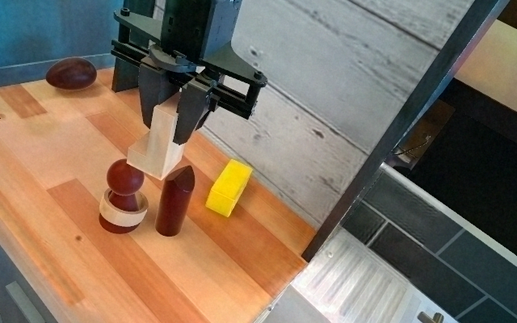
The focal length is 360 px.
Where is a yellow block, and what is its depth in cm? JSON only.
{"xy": [226, 201], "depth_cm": 37.9}
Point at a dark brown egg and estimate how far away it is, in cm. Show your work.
Position in the image: (58, 73)
Edges: (71, 57), (71, 90)
Apparent span = 90 - 57 = 33 px
Physical span ~ 4.0 cm
Distance = focal length * physical span / apparent span = 360 * 4.0 / 33 = 43.6 cm
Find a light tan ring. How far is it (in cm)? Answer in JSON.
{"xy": [129, 220], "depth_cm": 32.6}
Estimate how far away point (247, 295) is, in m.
0.332
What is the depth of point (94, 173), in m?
0.380
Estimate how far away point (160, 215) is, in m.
0.336
